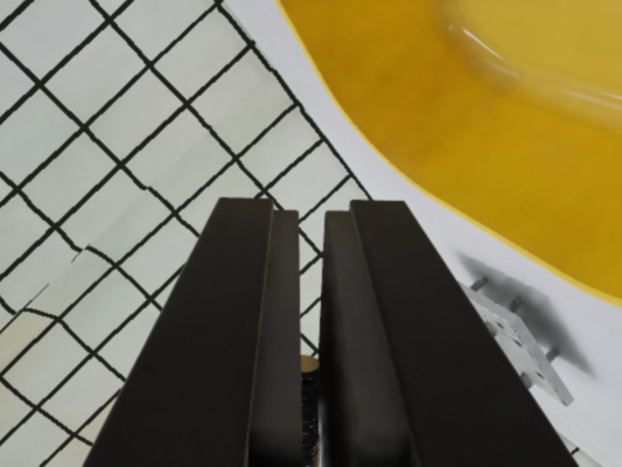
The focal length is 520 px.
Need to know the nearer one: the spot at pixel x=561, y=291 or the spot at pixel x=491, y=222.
the spot at pixel x=491, y=222
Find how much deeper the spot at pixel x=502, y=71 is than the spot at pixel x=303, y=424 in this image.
157 millimetres
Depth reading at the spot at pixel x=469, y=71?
232 millimetres
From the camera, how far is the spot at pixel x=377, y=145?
237 millimetres
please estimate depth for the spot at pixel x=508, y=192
204 millimetres
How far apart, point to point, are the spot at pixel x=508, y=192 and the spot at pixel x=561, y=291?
201 millimetres
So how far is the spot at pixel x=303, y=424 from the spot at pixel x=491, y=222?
154 millimetres
